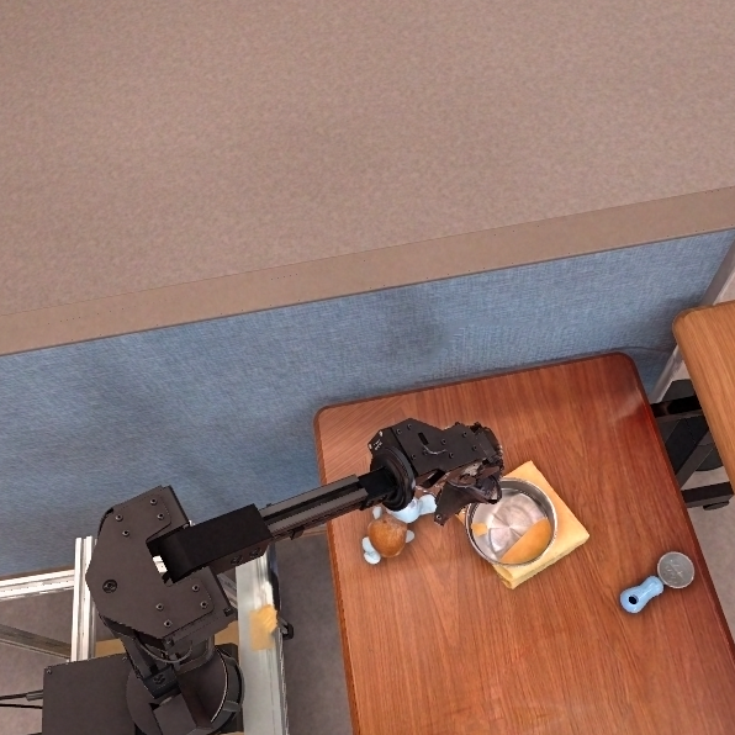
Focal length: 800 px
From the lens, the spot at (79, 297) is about 1.87 m away.
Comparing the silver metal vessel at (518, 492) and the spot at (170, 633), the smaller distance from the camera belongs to the spot at (170, 633).
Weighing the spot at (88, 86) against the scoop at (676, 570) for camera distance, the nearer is the scoop at (676, 570).
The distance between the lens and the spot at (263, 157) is 1.98 m.
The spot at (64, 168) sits 2.05 m from the camera.
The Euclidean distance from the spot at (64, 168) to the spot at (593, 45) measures 1.38 m.
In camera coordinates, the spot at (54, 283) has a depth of 1.89 m.
